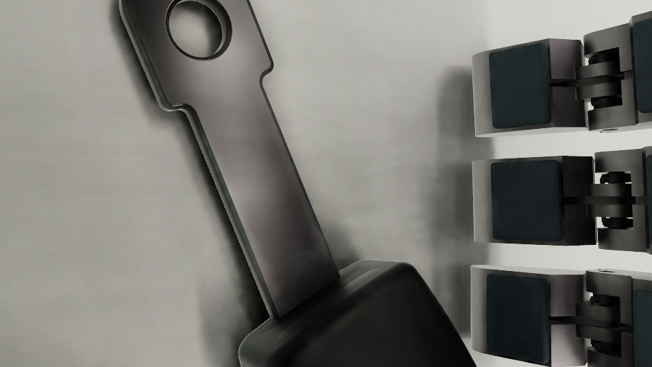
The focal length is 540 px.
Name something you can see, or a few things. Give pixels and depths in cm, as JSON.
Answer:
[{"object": "black seat belt buckle", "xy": [326, 361], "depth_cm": 11.4}]

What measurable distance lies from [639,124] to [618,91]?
0.038 feet

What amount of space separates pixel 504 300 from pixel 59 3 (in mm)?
135

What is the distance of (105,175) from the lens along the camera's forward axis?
11.2 cm

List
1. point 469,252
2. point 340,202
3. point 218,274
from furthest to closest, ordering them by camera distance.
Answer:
point 469,252 > point 340,202 > point 218,274

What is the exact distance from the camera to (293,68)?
0.456 ft

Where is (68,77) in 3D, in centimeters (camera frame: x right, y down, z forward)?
(-5.4, -2.2, 10.8)

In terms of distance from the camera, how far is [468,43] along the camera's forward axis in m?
0.177

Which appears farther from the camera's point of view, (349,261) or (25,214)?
(349,261)

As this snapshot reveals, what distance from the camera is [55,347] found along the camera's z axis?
10.6cm

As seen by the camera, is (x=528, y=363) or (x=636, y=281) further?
(x=528, y=363)

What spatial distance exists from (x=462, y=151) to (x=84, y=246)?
0.116 meters

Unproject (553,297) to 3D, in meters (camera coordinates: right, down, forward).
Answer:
(0.060, 0.030, 0.150)

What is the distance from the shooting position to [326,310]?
0.394 feet

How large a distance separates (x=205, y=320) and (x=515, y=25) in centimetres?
14.4

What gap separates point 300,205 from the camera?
0.429 feet

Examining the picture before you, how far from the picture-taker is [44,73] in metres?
0.105

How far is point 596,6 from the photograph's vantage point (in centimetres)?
21.8
